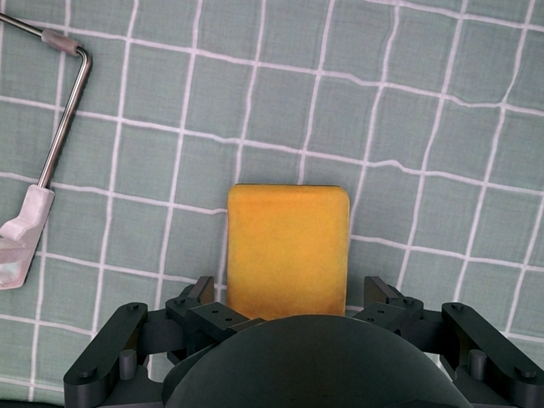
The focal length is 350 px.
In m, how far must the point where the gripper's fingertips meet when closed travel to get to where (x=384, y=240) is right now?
0.071

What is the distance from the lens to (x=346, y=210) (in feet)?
0.626

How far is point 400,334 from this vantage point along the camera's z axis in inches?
5.10

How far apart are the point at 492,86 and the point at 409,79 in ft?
0.166

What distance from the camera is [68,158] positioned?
218 millimetres

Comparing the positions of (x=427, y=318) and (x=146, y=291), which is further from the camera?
(x=146, y=291)

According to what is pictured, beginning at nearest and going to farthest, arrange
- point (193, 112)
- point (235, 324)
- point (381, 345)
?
point (381, 345) < point (235, 324) < point (193, 112)

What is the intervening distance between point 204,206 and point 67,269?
9.9 centimetres

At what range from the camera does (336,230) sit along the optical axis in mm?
192

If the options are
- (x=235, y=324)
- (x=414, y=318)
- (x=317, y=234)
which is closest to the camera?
(x=235, y=324)

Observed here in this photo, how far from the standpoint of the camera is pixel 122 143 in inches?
8.55

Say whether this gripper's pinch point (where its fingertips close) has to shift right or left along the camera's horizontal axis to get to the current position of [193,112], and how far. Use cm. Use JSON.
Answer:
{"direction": "left", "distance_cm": 5.8}

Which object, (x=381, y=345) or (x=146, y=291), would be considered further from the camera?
(x=146, y=291)

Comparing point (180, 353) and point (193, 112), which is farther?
point (193, 112)

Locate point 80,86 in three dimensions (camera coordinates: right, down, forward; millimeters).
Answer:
(-115, -71, 208)

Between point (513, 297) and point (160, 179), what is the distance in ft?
0.794

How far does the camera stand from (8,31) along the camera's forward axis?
0.210 m

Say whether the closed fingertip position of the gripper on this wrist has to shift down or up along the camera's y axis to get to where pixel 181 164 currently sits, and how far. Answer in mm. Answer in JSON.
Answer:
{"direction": "up", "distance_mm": 75}

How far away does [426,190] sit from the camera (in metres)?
0.220

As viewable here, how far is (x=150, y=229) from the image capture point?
0.223 metres

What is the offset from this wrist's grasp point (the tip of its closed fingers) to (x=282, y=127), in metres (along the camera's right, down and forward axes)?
(-0.003, -0.097, 0.012)

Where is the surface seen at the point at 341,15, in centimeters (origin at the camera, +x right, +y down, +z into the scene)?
(4.1, -11.3, 20.7)

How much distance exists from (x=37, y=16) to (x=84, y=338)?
0.204 meters

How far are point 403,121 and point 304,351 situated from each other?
0.188 meters

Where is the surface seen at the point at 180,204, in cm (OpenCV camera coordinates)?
(-5.8, 0.0, 22.1)

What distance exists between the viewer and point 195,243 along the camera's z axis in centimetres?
22.4

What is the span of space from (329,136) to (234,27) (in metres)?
0.087
